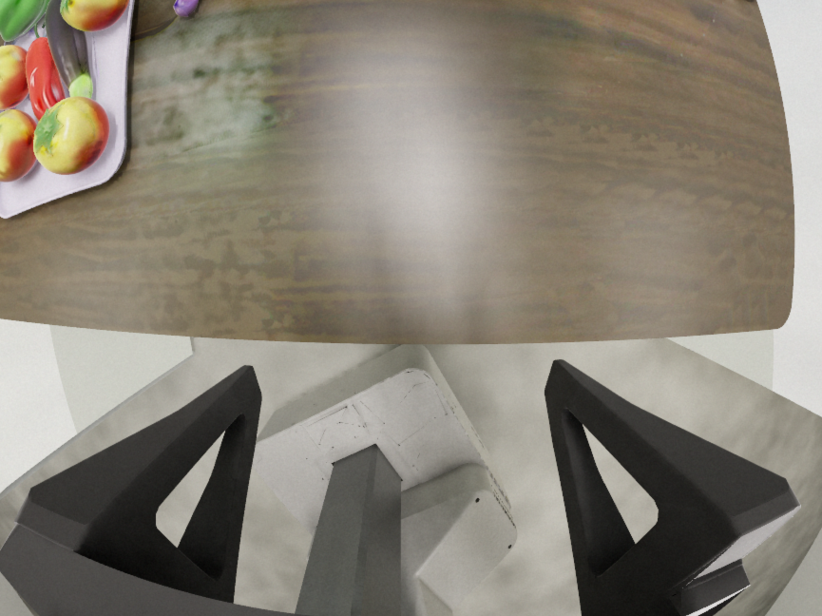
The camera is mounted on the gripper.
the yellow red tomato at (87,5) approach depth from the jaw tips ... 214 mm
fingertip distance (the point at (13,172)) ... 415 mm
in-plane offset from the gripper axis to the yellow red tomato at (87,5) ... left: 268 mm; up: 185 mm
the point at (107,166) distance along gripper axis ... 206 mm
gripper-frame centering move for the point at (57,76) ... left: 333 mm; up: 134 mm
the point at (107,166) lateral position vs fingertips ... left: 260 mm
